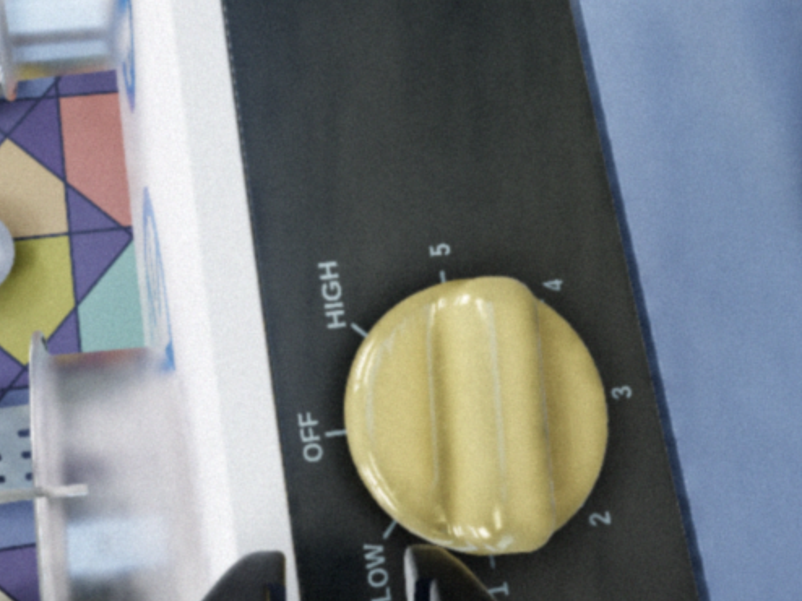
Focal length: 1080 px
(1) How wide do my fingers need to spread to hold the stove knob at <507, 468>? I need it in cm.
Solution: 3.8
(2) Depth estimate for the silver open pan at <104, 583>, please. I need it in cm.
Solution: 19.7
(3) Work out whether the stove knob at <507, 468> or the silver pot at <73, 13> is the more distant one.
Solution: silver pot
